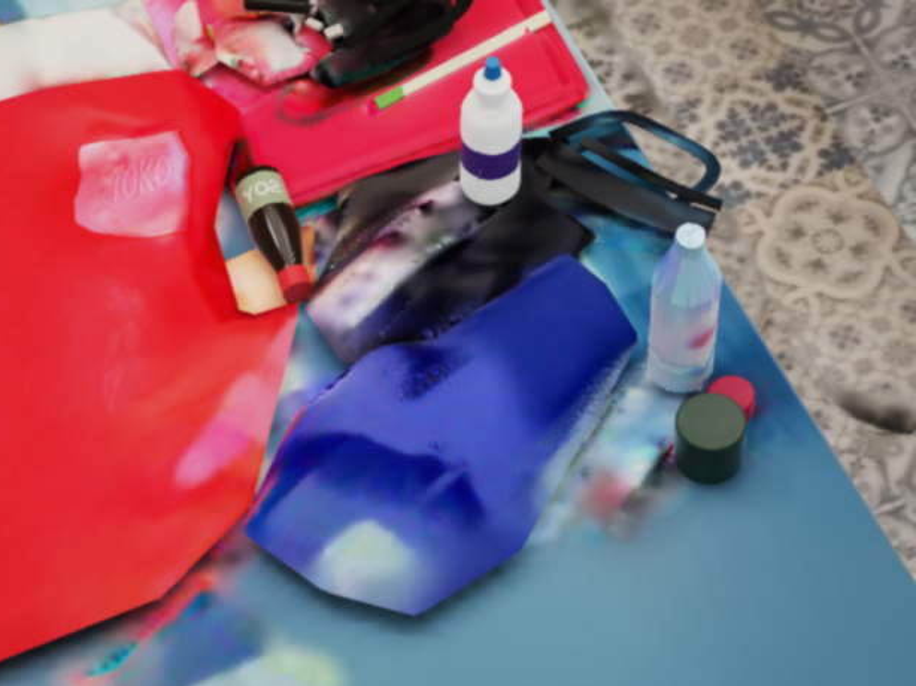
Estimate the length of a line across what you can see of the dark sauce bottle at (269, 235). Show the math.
Real size ~ 4.9 cm
Edge pixels: (253, 242), (299, 225)
Size in the image = sqrt((299 - 253)**2 + (242 - 225)**2) = 49 px
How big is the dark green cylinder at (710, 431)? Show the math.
Real size ~ 8.7 cm
Edge pixels: (708, 484), (712, 392)
Size in the image = sqrt((712 - 708)**2 + (484 - 392)**2) = 92 px
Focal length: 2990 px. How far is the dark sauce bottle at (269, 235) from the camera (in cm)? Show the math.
Depth = focal length * real size / size in the image = 2990 * 4.9 / 49 = 299.0 cm
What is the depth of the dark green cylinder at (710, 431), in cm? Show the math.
Depth = focal length * real size / size in the image = 2990 * 8.7 / 92 = 282.7 cm
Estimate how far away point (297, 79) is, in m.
3.101
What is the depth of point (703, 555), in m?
2.769
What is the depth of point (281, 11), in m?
3.126
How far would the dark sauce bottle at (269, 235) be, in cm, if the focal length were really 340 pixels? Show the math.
Depth = focal length * real size / size in the image = 340 * 4.9 / 49 = 34.0 cm
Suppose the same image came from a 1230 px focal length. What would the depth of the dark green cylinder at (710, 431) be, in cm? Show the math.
Depth = focal length * real size / size in the image = 1230 * 8.7 / 92 = 116.3 cm
